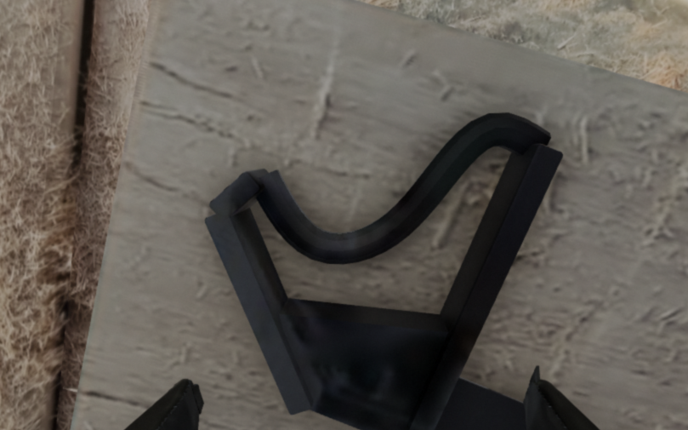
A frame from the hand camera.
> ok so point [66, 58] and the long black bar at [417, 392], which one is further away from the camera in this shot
Point [66, 58].
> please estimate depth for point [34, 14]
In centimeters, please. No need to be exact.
72 cm.
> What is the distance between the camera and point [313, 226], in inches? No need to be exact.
4 in.
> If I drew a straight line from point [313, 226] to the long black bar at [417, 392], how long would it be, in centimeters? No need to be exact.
6 cm.
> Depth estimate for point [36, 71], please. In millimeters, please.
741 mm.
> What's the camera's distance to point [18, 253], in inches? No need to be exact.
32 in.
